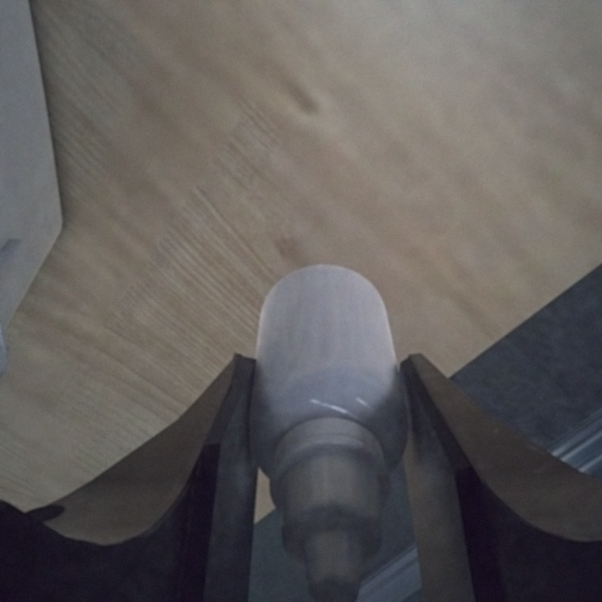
How far away from the viewer does the point at [233, 400] sit? 118 mm
How far away from the viewer does the point at [206, 549] sit? 89 mm
How far away from the viewer does the point at [328, 147] sit? 319 mm
How far away from the viewer does the point at [335, 267] sit? 166 mm
